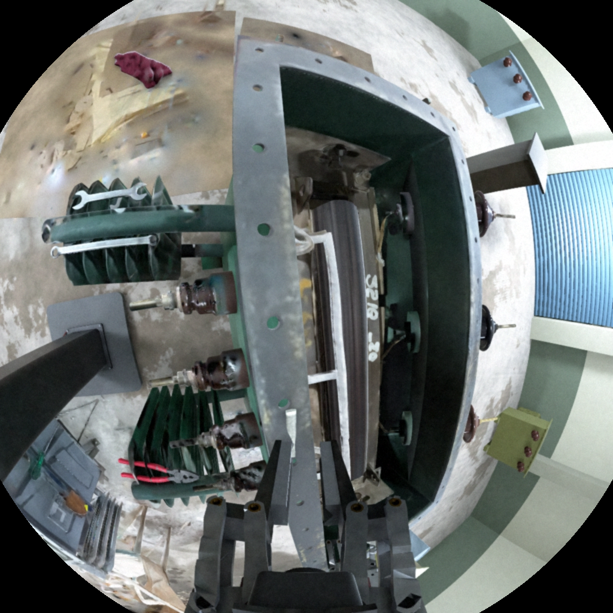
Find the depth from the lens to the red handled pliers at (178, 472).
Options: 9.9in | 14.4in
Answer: 14.4in
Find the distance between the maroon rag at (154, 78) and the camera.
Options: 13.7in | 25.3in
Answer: 25.3in
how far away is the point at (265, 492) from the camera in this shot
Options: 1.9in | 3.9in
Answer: 3.9in
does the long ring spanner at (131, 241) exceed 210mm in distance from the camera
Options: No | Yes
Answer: Yes
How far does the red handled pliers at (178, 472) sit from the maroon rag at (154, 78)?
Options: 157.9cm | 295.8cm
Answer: 157.9cm
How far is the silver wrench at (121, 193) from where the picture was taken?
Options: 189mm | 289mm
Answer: 289mm
